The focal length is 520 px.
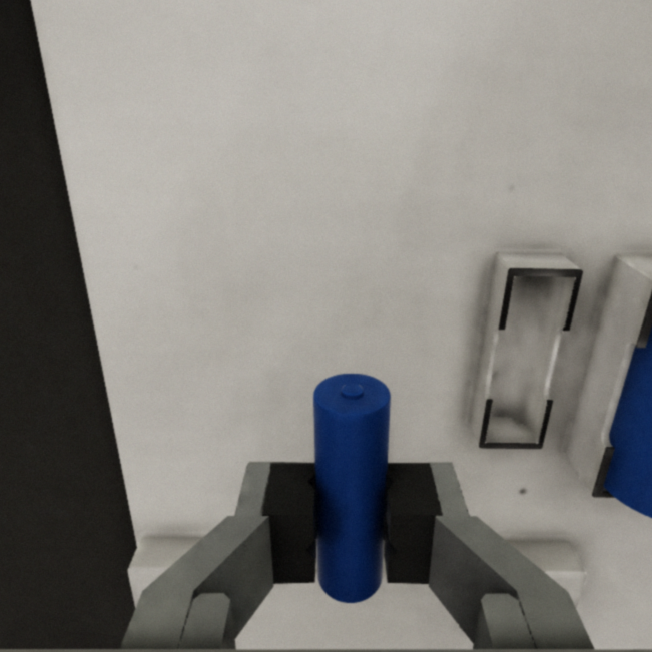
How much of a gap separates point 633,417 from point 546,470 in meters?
0.04

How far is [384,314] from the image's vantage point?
14.6 cm

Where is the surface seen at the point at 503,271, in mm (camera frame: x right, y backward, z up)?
(45, -130, 14)

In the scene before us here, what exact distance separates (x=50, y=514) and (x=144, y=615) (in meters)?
0.14

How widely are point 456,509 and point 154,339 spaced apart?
0.10 meters

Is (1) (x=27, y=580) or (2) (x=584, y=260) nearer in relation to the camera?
(2) (x=584, y=260)

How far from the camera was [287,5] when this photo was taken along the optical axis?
114 mm

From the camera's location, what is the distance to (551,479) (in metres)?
0.17

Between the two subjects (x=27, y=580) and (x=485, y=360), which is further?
(x=27, y=580)

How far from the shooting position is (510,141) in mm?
125

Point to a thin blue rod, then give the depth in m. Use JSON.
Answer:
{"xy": [351, 449], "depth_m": 0.097}

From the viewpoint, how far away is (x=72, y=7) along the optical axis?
0.376 feet

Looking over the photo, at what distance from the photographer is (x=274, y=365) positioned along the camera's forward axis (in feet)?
0.50

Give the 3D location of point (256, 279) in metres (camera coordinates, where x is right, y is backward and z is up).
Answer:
(-0.019, -0.142, 0.013)

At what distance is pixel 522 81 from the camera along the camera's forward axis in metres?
0.12

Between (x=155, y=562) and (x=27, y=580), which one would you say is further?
(x=27, y=580)

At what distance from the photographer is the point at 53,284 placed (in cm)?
15.2
